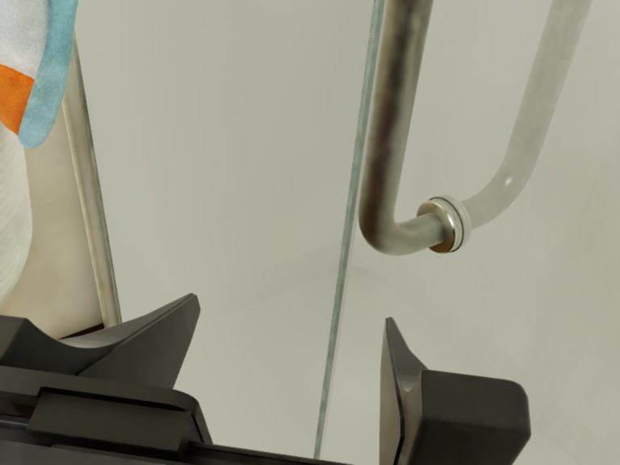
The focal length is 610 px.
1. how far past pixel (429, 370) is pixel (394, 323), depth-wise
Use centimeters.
10.2
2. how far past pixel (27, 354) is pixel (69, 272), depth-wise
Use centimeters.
113.3
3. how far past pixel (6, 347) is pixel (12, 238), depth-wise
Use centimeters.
46.0
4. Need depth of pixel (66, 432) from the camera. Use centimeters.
11.3
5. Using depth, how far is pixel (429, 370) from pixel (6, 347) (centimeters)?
8.5
